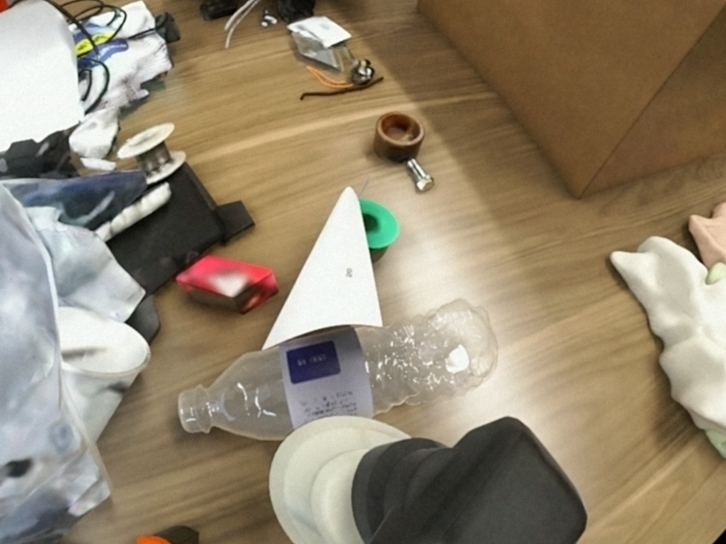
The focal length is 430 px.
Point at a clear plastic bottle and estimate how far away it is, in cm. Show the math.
Position in the image: (314, 371)
Edge pixels: (180, 418), (496, 338)
Size in pixels = √((496 − 180)² + (418 − 338)²) = 326 px
Actual size ≈ 21.1 cm
Depth = focal length × actual size / size in pixels = 430 × 21.1 / 326 = 27.8 cm
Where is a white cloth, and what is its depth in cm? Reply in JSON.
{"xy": [680, 279], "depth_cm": 28.8}
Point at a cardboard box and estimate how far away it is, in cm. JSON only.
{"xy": [655, 55], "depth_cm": 20.6}
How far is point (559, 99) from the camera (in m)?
0.328
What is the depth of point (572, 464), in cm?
28.8
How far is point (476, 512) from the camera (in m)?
0.063
